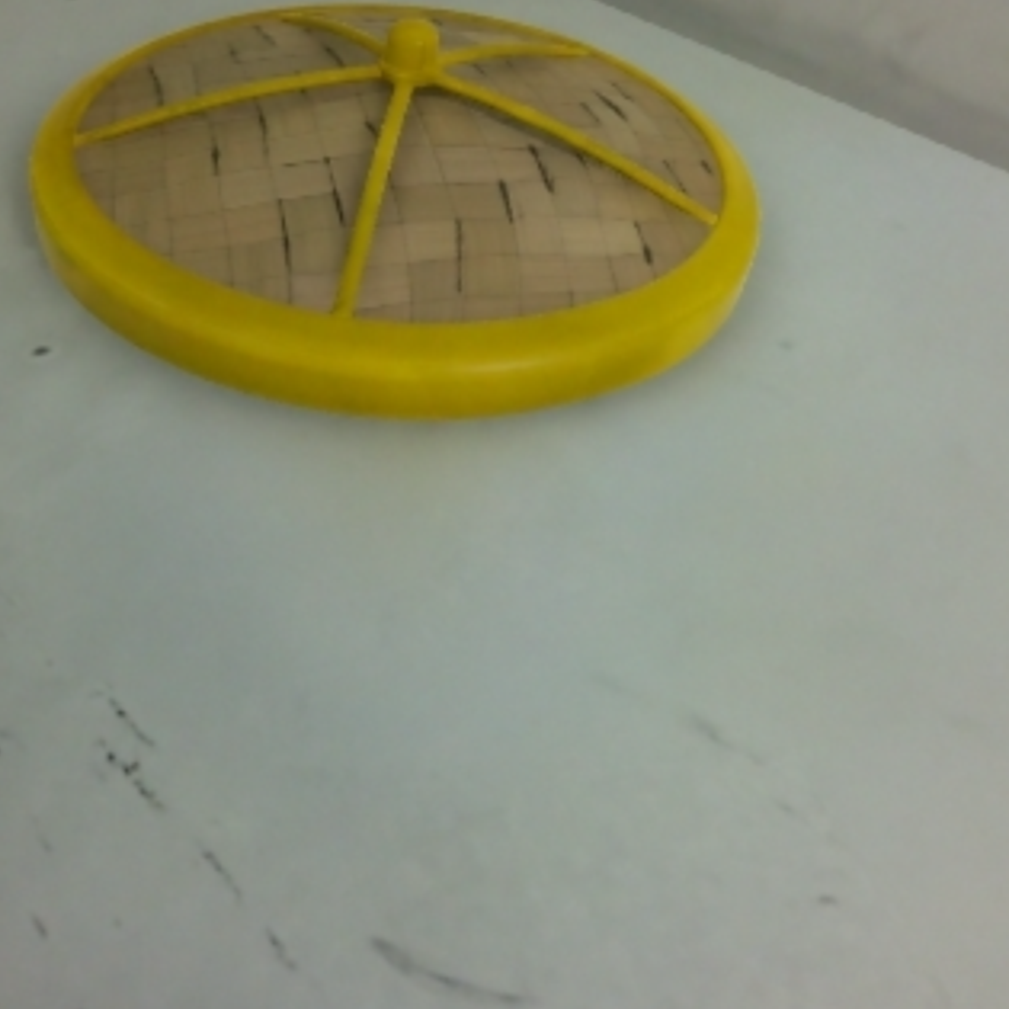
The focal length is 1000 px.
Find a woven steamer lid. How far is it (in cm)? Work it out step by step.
Position in the image: (443, 139)
Endpoints: (36, 211), (759, 211)
Apparent span = 759 − 36 = 723 px
Physical span ≈ 20.3 cm
Depth = focal length × physical span / apparent span = 1000 × 20.3 / 723 = 28.1 cm
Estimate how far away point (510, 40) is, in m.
0.362
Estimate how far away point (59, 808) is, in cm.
16.9
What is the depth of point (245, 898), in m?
0.161
